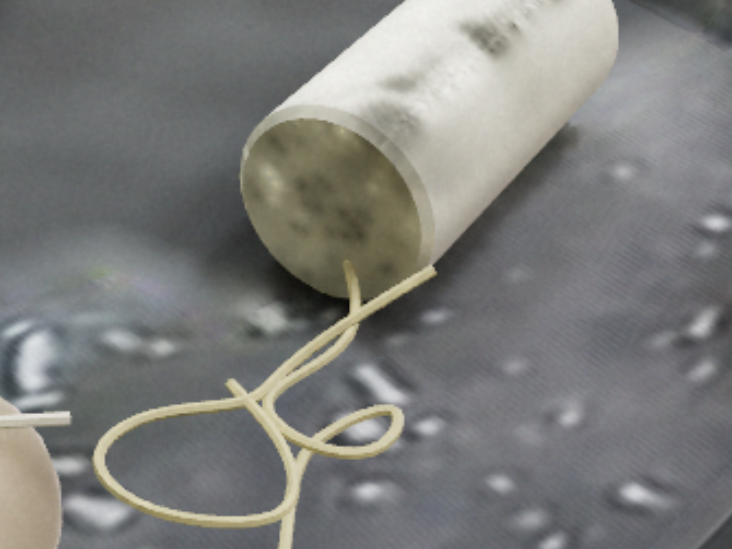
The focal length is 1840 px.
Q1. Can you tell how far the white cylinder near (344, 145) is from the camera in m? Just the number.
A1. 0.271

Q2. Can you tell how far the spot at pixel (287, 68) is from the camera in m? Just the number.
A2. 0.341

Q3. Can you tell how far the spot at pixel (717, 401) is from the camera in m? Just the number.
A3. 0.282

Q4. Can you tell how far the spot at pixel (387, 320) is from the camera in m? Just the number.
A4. 0.287

